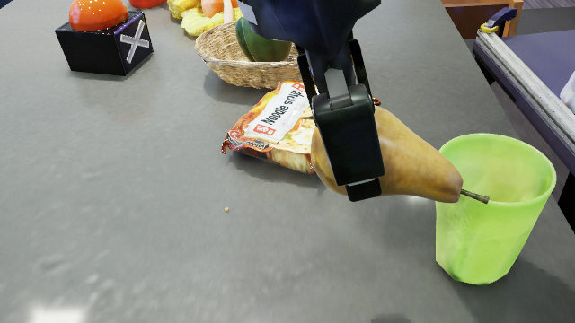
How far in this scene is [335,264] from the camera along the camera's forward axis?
442mm

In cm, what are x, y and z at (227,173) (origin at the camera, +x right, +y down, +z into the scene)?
(-7.0, 1.4, 55.6)

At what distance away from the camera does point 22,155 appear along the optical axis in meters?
0.614

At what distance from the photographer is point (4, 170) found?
0.592 metres

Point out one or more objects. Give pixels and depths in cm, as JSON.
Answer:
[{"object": "black box", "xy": [128, 40], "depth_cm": 75.3}, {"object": "pear", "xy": [416, 170], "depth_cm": 29.5}]

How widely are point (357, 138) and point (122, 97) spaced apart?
0.569 metres

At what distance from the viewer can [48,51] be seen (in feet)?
2.838

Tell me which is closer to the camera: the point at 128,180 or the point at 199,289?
the point at 199,289

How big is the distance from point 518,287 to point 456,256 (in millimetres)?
68

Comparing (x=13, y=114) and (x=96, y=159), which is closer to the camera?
(x=96, y=159)

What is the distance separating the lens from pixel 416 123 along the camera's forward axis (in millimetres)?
609

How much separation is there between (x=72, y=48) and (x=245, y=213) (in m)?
0.463

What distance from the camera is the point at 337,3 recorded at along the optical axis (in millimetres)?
216

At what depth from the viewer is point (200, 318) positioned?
407 mm

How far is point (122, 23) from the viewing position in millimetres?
750

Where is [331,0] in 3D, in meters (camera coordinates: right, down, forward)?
(0.020, -0.073, 0.214)

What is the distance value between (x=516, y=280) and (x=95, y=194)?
1.460 ft

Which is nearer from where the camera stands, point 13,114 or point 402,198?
point 402,198
